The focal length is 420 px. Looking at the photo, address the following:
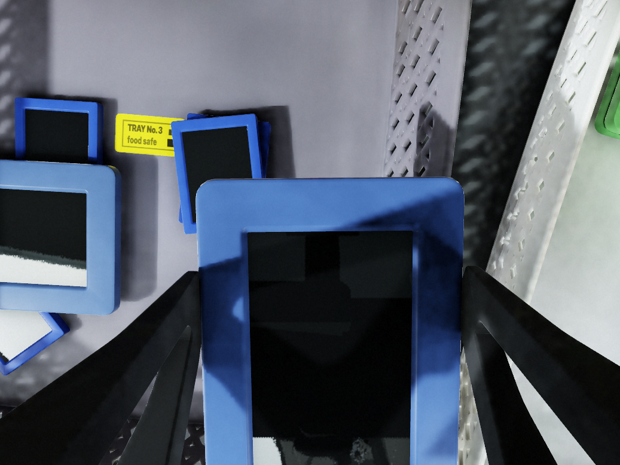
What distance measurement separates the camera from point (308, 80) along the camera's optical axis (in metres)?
0.206

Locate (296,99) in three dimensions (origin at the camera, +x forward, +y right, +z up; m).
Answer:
(0.207, -0.007, 0.066)

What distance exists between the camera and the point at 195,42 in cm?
20.6

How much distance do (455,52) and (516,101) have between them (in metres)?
0.085

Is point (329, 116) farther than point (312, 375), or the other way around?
point (329, 116)

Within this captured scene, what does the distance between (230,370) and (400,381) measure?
0.049m

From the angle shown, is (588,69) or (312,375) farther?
(588,69)

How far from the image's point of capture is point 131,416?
22.5 cm

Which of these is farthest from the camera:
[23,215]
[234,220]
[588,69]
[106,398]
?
[23,215]

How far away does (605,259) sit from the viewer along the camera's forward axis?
0.212 metres

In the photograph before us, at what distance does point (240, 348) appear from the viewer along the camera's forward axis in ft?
0.386

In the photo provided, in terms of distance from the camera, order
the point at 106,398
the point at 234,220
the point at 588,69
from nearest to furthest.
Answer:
the point at 106,398
the point at 234,220
the point at 588,69

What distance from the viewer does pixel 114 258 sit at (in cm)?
20.4

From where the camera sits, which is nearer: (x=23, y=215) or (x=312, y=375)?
(x=312, y=375)

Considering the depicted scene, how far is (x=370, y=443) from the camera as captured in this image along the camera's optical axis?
0.398 ft

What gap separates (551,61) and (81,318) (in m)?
0.275

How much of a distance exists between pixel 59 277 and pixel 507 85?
0.243 meters

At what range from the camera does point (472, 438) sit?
0.542 feet

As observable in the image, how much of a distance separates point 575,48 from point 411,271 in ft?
0.451

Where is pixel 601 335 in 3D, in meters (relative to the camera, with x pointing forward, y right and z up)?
(0.216, 0.153, -0.054)

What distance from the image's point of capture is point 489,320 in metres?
0.097

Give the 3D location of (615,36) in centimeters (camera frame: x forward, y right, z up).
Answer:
(13.8, 10.2, 6.6)

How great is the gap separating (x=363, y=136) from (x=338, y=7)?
63 millimetres
